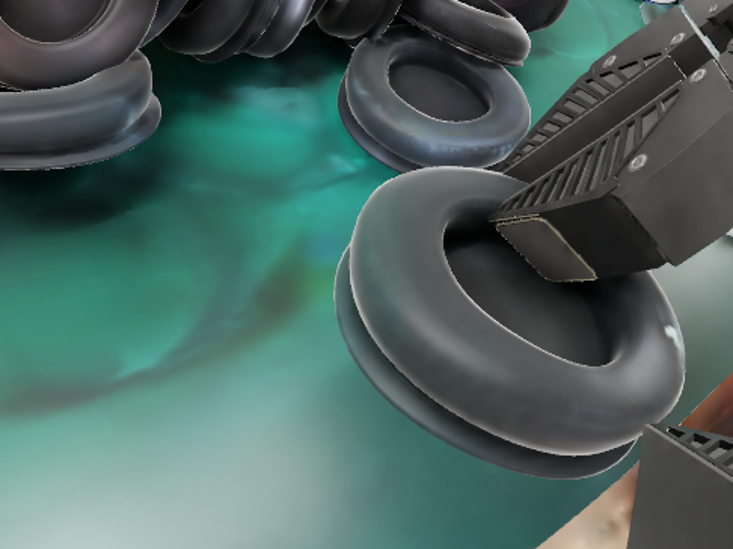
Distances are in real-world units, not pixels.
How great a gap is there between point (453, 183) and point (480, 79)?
183mm

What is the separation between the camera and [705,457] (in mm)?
93

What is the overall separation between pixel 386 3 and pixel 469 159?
0.085 meters

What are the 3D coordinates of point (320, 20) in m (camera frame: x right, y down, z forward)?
(-0.022, -0.132, 0.352)

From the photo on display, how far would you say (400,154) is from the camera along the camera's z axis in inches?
12.63

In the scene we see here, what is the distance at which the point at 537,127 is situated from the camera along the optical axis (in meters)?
0.204

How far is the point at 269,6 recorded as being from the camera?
29.2cm

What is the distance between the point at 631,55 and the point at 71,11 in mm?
206

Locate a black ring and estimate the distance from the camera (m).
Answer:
[463,29], 0.335 m

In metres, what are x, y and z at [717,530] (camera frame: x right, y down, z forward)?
(0.049, 0.035, 0.086)

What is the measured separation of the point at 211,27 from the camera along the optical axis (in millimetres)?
293

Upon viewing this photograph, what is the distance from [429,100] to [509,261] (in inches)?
6.77

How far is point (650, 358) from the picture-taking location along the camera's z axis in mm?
167

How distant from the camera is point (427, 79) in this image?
36.0 centimetres

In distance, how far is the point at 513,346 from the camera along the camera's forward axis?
0.148 m
